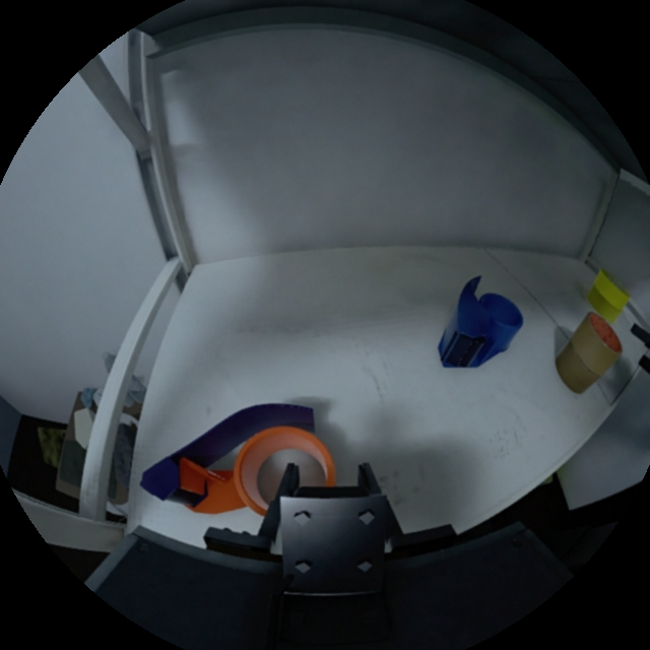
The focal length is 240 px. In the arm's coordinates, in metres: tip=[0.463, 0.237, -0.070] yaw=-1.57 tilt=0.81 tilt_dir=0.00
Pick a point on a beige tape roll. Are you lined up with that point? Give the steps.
Beige tape roll: pixel (598, 347)
Where the gripper would land, going straight down: (328, 476)
Gap right in the picture ≈ 0.363 m
Gap up in the picture ≈ 0.071 m
Picture right, in the arm's axes = (cos(yaw), sin(yaw)) = (cos(-1.57), sin(-1.57)) = (0.001, -1.000)
Picture up, in the arm's axes = (-sin(yaw), cos(yaw)) = (1.000, 0.001)
Move = gap right × picture right + gap up × picture up = 0.363 × (0.001, -1.000) + 0.071 × (1.000, 0.001) = (0.071, -0.363) m
Goal = tip + move = (0.463, 0.237) + (0.071, -0.363) = (0.534, -0.126) m
Distance to move = √(0.071² + (-0.363)²) = 0.370 m
Lined up (within 0.02 m)? 0.370 ≥ 0.02, so no
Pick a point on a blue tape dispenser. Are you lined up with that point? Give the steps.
Blue tape dispenser: pixel (478, 335)
Where the gripper would land, going straight down: (328, 476)
Gap right in the picture ≈ 0.164 m
Gap up in the picture ≈ 0.123 m
Picture right, in the arm's axes = (cos(yaw), sin(yaw)) = (cos(-1.57), sin(-1.57)) = (0.001, -1.000)
Picture up, in the arm's axes = (-sin(yaw), cos(yaw)) = (1.000, 0.001)
Move = gap right × picture right + gap up × picture up = 0.164 × (0.001, -1.000) + 0.123 × (1.000, 0.001) = (0.123, -0.164) m
Goal = tip + move = (0.463, 0.237) + (0.123, -0.164) = (0.586, 0.073) m
Distance to move = √(0.123² + (-0.164)²) = 0.205 m
Lined up (within 0.02 m)? 0.205 ≥ 0.02, so no
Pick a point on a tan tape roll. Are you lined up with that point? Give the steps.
Tan tape roll: pixel (580, 376)
Where the gripper would land, going straight down: (328, 476)
Gap right in the picture ≈ 0.365 m
Gap up in the picture ≈ 0.062 m
Picture right, in the arm's axes = (cos(yaw), sin(yaw)) = (cos(-1.57), sin(-1.57)) = (0.001, -1.000)
Picture up, in the arm's axes = (-sin(yaw), cos(yaw)) = (1.000, 0.001)
Move = gap right × picture right + gap up × picture up = 0.365 × (0.001, -1.000) + 0.062 × (1.000, 0.001) = (0.062, -0.365) m
Goal = tip + move = (0.463, 0.237) + (0.062, -0.365) = (0.525, -0.128) m
Distance to move = √(0.062² + (-0.365)²) = 0.370 m
Lined up (within 0.02 m)? 0.370 ≥ 0.02, so no
